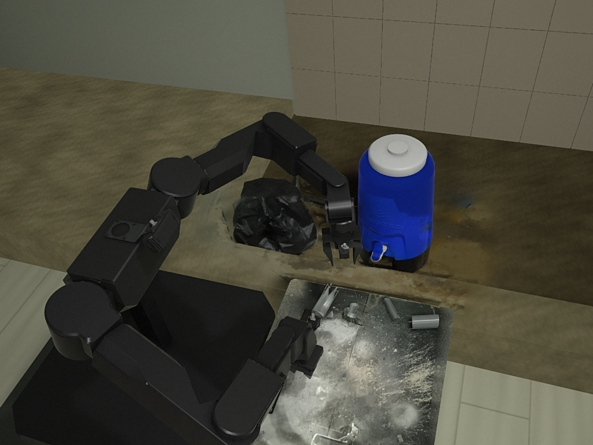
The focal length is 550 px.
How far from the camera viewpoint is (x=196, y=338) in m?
1.632

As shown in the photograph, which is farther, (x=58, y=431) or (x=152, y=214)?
(x=58, y=431)

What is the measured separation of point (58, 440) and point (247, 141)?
0.928 meters

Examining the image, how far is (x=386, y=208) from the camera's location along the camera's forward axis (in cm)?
168.2

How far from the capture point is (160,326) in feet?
5.097

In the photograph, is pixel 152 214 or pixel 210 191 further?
pixel 210 191

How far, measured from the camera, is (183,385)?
1.000 meters

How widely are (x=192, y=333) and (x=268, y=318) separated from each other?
0.230 meters

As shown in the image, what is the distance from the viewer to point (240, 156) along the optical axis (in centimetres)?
143.2

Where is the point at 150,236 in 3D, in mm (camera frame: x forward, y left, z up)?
(1093, 288, -27)

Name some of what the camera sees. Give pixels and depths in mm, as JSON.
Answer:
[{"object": "black plastic bag", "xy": [268, 226], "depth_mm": 1849}, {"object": "blue water jug", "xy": [388, 219], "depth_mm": 1709}]

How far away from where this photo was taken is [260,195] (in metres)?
1.797

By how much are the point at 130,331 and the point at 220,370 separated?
21.45 inches

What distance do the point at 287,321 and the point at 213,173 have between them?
0.412 meters

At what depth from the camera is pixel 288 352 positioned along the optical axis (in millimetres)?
1152

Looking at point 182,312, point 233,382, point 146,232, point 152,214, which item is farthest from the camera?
point 182,312

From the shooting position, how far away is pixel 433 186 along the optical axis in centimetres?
170.9

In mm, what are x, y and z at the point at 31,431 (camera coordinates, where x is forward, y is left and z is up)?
(1470, 705, -557)
